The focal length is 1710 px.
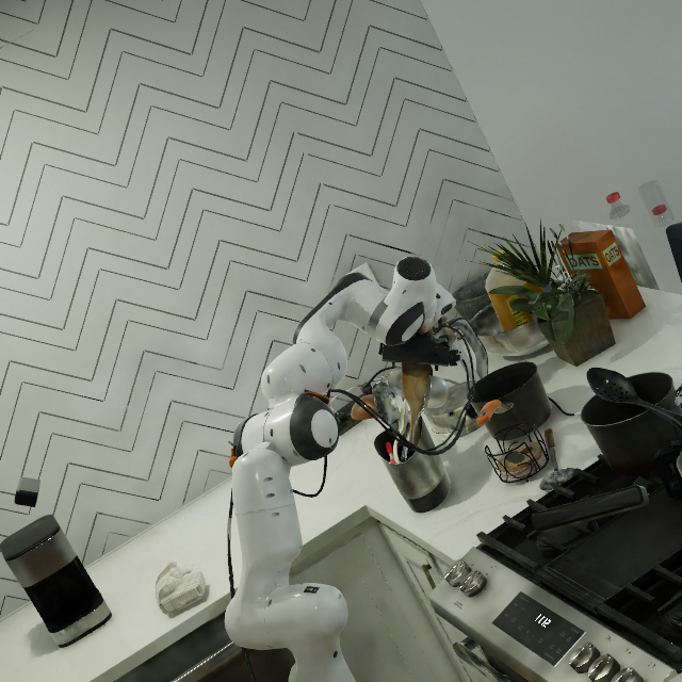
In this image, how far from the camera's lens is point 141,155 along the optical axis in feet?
13.764

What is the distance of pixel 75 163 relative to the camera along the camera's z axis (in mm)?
4144

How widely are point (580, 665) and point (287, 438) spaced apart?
0.660 metres

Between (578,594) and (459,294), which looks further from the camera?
(459,294)

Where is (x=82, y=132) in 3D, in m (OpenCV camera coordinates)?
(-0.625, -0.504, 4.139)

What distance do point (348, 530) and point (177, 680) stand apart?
1.641 ft

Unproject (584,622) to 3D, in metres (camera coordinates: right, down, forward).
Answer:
(0.414, 0.480, 2.913)

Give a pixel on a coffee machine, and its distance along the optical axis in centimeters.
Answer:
(47, 586), 398.1 centimeters

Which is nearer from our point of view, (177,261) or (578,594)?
(578,594)

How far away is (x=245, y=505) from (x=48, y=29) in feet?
5.128

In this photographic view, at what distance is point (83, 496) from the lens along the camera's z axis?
426.7 cm

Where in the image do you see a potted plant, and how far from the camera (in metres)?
(584, 315), 3.948 metres

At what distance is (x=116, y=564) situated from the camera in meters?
4.220

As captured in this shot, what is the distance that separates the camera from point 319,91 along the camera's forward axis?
4325mm

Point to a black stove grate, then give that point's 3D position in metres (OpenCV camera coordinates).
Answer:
[609,614], at (0.447, 0.456, 2.858)

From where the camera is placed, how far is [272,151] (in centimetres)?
430.6

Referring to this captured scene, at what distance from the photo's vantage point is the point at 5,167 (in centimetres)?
409.0

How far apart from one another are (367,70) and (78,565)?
1.440 metres

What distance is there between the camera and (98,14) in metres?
4.112
